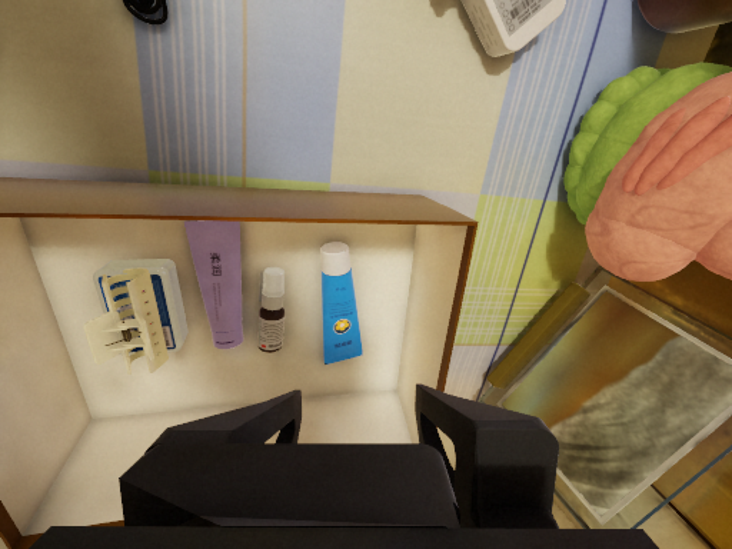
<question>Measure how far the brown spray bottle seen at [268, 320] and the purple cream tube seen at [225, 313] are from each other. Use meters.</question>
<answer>0.039 m</answer>
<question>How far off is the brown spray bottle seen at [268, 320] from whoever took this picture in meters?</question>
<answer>0.331 m</answer>
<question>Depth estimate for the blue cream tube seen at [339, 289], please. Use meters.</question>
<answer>0.329 m</answer>
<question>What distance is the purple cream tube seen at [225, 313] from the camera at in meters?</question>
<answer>0.318 m</answer>
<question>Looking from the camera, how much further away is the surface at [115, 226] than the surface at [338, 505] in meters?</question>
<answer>0.228 m</answer>
